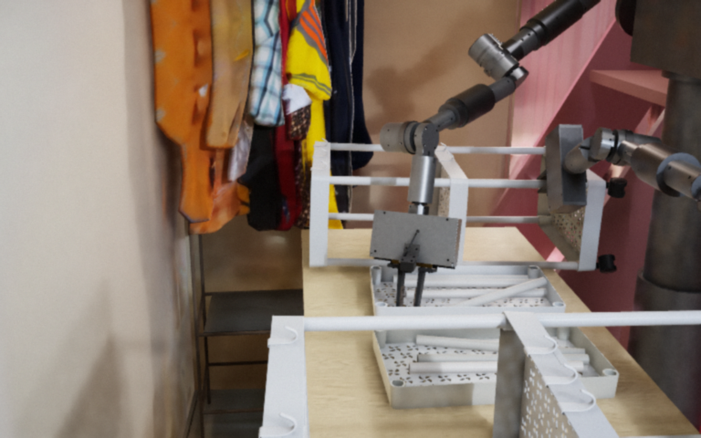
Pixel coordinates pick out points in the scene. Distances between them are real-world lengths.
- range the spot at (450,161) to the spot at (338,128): 1.5 feet
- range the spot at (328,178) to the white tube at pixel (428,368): 1.6 feet
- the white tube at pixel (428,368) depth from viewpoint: 3.7 feet
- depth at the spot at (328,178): 4.9 feet
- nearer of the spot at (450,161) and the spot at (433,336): The spot at (433,336)
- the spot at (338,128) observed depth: 6.6 feet
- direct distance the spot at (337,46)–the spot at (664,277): 3.3 feet
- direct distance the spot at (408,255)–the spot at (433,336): 0.5 feet
